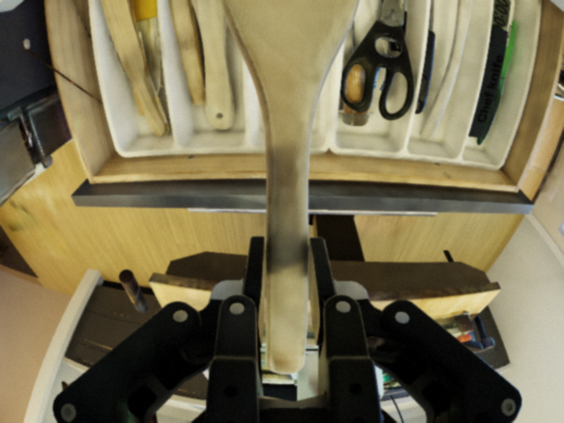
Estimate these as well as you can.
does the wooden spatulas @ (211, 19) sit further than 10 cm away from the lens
yes

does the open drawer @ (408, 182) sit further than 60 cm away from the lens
no

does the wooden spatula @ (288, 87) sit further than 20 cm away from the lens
no

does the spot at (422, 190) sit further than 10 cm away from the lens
yes

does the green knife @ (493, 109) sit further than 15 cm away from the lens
yes

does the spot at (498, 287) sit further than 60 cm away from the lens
no

